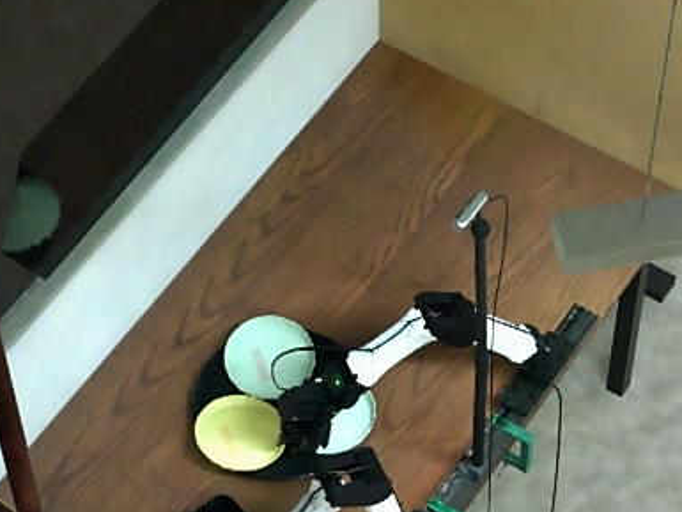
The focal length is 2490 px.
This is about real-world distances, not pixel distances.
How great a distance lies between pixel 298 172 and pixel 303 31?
1.136 ft

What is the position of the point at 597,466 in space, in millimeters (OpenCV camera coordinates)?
(606, 497, 5875)

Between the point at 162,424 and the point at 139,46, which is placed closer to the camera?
the point at 139,46

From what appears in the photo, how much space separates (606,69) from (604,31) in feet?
0.398

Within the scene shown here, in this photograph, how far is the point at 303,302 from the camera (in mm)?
5264

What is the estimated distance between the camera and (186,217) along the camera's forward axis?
17.089ft

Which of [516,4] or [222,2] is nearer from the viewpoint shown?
[222,2]

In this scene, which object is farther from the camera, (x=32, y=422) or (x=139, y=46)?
(x=32, y=422)

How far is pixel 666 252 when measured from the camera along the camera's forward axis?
3.249 metres

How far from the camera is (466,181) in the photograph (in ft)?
17.824

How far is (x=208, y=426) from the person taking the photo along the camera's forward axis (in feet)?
16.631

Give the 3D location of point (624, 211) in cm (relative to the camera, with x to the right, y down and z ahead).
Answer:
(37.0, -5.8, 325.7)

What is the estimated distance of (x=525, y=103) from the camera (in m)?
5.509

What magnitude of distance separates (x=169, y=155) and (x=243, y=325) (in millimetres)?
411

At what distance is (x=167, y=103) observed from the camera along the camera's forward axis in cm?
493.8

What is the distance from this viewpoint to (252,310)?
5.253m

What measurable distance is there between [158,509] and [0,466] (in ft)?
1.076
